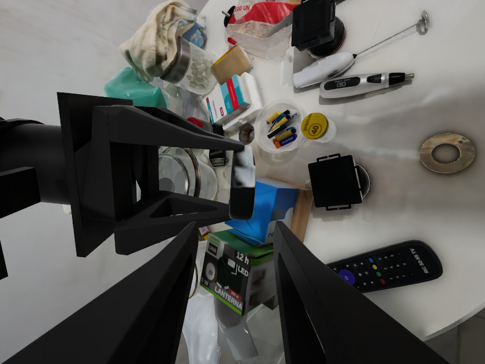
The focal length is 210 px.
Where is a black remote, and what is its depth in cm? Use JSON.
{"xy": [414, 262], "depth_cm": 27.7}
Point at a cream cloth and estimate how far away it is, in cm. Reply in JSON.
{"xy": [166, 27], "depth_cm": 49.1}
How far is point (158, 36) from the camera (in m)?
0.468
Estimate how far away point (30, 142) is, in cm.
13.6
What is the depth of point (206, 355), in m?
0.422
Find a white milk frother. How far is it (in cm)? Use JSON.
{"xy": [323, 69], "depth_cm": 36.0}
